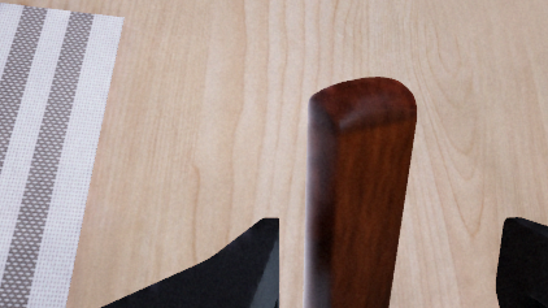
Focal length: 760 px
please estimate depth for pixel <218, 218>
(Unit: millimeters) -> About 327 millimeters.
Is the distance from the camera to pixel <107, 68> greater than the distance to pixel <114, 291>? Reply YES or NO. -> YES.
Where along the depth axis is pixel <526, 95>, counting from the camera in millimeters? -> About 399 millimeters.
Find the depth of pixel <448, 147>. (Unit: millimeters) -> About 371 millimeters.
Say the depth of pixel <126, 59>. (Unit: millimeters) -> About 369 millimeters.
